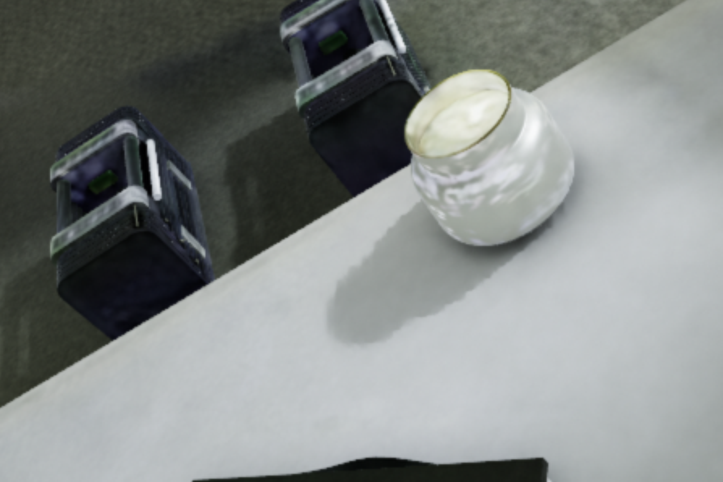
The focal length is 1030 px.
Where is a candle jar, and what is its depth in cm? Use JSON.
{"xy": [476, 133], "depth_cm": 51.7}
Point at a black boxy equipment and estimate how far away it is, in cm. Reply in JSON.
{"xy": [112, 219], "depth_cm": 126.0}
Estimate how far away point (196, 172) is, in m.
1.565
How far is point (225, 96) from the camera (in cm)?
168.3
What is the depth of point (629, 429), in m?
0.418
